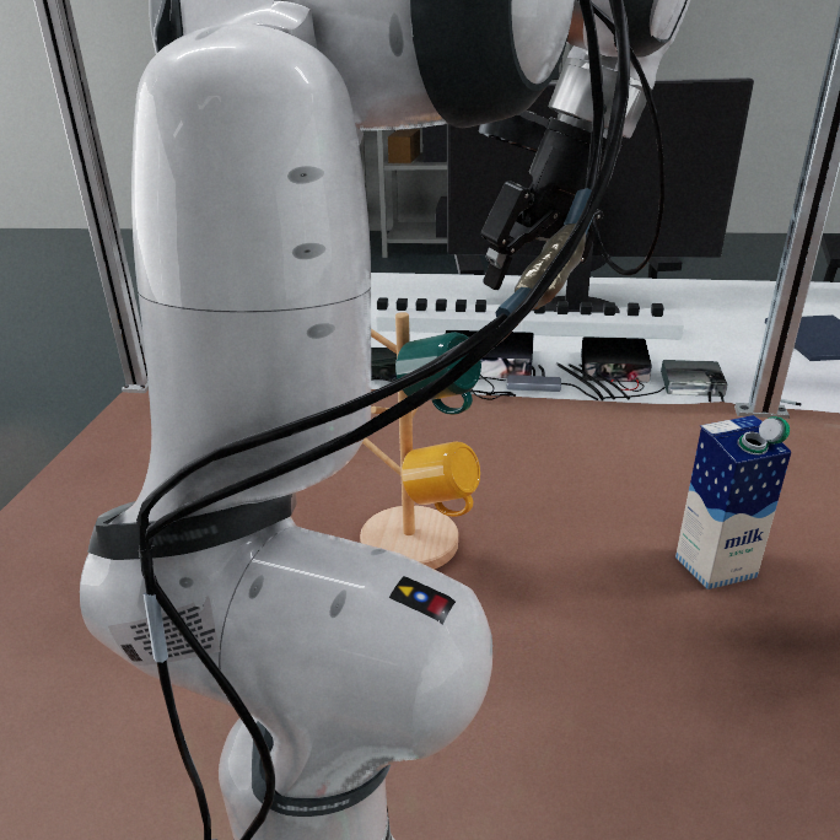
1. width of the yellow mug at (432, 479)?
~95 mm
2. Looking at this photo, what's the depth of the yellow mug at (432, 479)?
~953 mm
